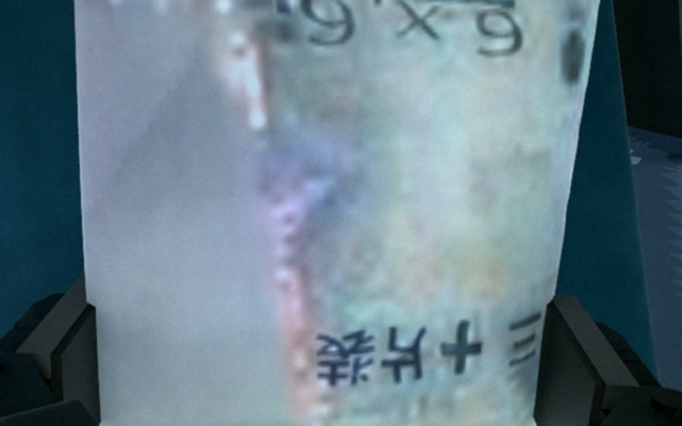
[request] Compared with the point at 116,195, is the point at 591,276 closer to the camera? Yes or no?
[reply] No
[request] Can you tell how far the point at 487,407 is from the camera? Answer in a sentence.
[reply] Looking through the camera, the point at 487,407 is about 138 mm away.
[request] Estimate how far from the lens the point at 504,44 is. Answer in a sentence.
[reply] The depth of the point at 504,44 is 123 mm.
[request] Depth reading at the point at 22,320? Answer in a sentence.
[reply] In camera coordinates, the point at 22,320 has a depth of 131 mm.
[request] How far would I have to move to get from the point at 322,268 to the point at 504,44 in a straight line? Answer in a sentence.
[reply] Measured in 3D, the distance from the point at 322,268 to the point at 504,44 is 46 mm.
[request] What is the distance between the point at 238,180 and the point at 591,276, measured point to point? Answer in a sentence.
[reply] Taking depth into account, the point at 238,180 and the point at 591,276 are 157 mm apart.
